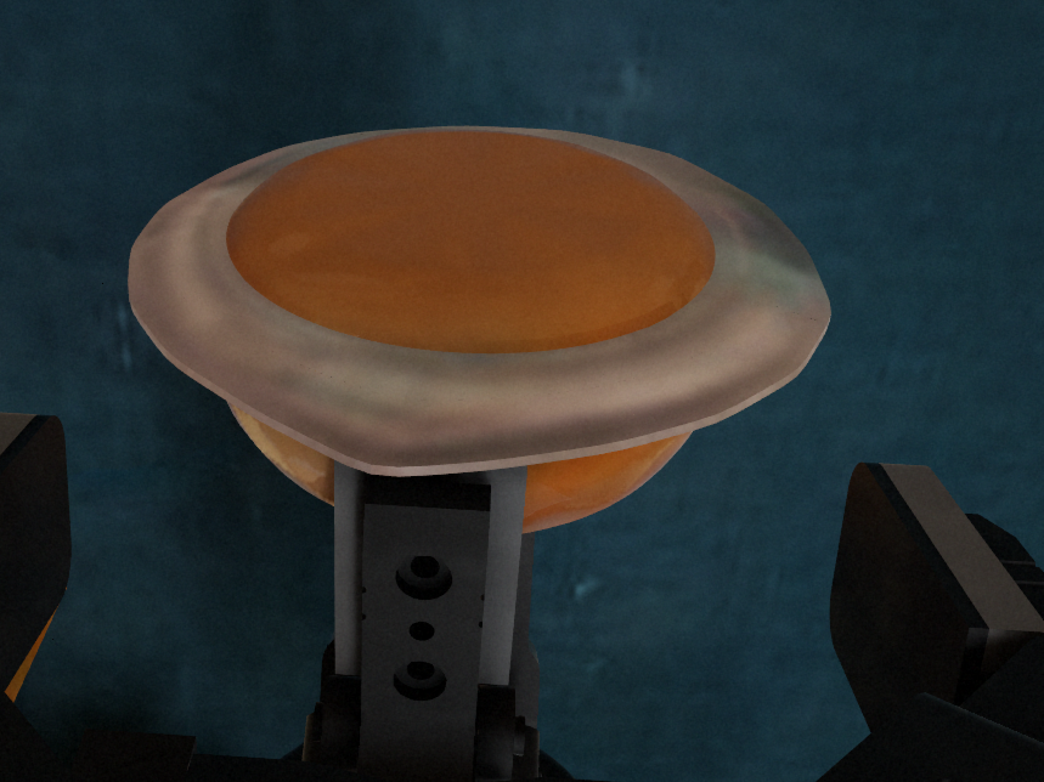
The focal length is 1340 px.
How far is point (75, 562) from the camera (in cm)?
48.1
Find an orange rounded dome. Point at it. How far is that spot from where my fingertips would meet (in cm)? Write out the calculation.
Where the fingertips would meet: at (451, 495), depth ~ 15.4 cm
Orange rounded dome: at (289, 260), depth ~ 16.4 cm
Ahead = object depth - fingertip depth = 16.4 - 15.4 = 1.0 cm
Right of the fingertips ~ -2.0 cm
Down from the fingertips ~ -2.8 cm
Straight-line distance = sqrt(ahead**2 + right**2 + down**2) = sqrt(1.0**2 + (-2.0)**2 + (-2.8)**2) = 3.6 cm
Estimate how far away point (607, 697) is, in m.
0.50
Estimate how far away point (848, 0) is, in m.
0.36
